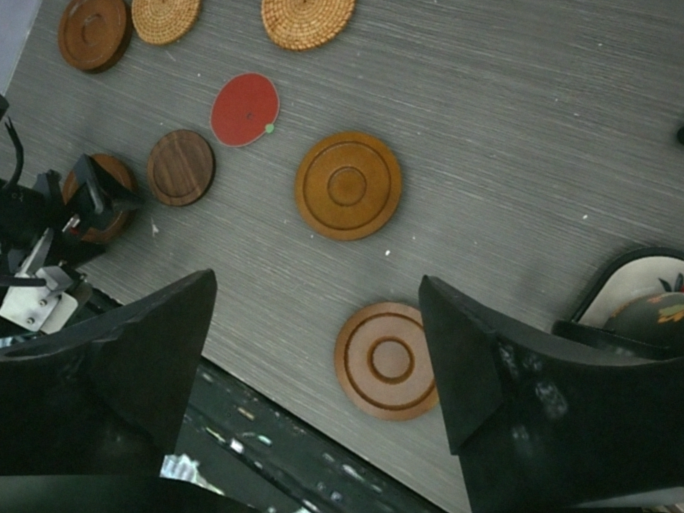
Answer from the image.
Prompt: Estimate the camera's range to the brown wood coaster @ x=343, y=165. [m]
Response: Roughly 0.370 meters.

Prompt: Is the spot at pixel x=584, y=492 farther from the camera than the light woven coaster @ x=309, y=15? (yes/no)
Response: No.

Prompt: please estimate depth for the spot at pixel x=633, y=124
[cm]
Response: Roughly 31.7 centimeters.

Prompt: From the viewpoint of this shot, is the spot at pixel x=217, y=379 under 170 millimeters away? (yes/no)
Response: No.

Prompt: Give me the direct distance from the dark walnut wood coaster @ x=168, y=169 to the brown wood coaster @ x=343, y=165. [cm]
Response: Roughly 21.1 centimeters.

